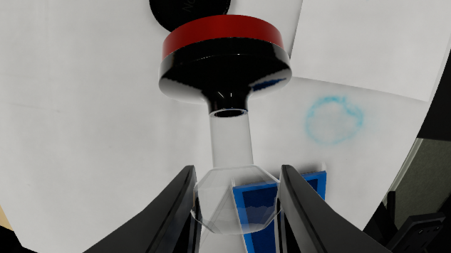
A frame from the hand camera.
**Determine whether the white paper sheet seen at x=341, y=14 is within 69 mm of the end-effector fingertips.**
no

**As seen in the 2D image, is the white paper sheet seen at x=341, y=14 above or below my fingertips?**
above

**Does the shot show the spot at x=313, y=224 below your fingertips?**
yes

